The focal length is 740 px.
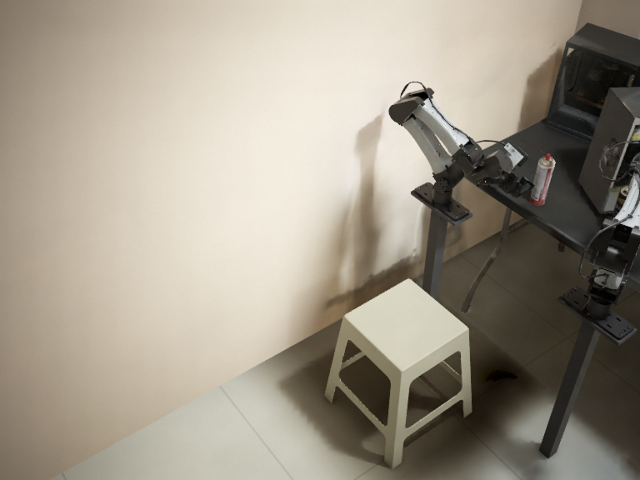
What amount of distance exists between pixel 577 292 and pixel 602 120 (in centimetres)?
57.6

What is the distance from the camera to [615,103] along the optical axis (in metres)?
2.232

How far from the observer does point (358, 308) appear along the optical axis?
7.985 feet

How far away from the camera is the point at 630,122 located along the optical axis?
2.157 metres

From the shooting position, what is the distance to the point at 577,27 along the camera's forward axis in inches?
112.21

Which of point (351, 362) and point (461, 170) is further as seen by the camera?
point (351, 362)

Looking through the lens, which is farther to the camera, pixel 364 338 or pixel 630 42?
pixel 630 42

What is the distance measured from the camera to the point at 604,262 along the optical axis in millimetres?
1744

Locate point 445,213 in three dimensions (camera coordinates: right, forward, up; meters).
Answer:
(0.405, 2.386, 0.085)

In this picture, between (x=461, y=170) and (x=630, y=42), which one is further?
(x=630, y=42)

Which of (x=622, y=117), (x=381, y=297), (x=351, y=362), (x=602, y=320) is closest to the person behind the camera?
(x=602, y=320)

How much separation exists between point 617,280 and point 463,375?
73.1 centimetres

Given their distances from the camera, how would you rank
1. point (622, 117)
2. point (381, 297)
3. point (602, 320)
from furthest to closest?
point (381, 297) > point (622, 117) > point (602, 320)

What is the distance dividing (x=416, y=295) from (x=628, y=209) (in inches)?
34.69

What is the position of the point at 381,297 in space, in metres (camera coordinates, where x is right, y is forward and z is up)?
(0.205, 2.472, -0.191)

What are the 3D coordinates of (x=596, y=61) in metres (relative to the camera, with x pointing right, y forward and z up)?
(0.988, 2.646, 0.639)

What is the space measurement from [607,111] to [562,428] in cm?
102.8

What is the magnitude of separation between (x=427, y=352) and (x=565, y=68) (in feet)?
3.809

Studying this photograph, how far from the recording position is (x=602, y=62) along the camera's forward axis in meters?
2.633

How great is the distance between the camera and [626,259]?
1714 millimetres

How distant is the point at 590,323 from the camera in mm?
2045

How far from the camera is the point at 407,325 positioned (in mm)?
2377

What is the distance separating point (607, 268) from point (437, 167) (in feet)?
2.334
